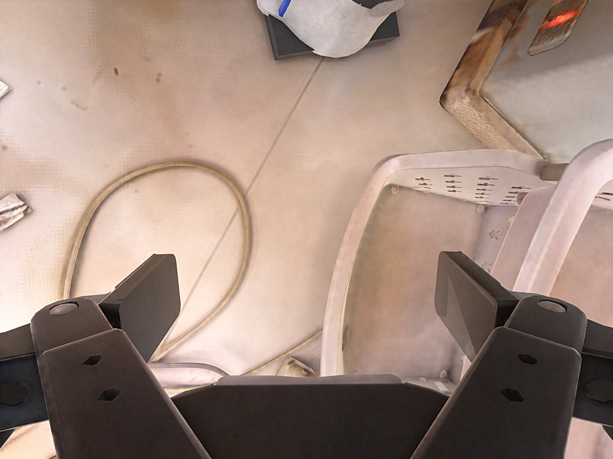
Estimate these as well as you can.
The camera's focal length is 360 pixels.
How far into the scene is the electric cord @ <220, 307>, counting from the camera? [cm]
approx. 45.7 centimetres
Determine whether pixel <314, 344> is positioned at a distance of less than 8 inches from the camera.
no
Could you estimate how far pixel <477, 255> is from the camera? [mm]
approx. 573 millimetres
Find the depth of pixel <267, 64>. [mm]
approx. 437 millimetres
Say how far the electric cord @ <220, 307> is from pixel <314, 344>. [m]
approx. 0.152 metres
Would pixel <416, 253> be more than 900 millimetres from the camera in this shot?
no
